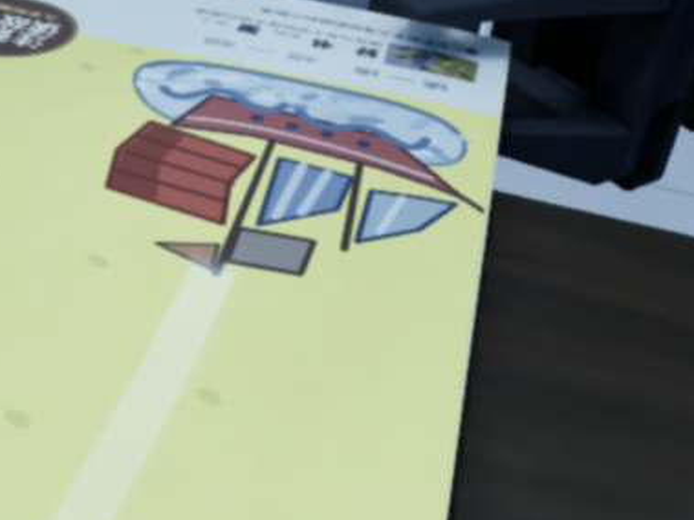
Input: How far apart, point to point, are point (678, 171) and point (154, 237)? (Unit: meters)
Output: 1.685 m.
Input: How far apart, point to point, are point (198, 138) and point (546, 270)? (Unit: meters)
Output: 0.088 m.
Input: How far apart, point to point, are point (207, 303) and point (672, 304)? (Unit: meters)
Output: 0.109 m.
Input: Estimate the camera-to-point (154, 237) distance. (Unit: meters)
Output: 0.243 m.
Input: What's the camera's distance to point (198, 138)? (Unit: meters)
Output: 0.276 m.
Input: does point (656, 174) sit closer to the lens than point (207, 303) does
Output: No.
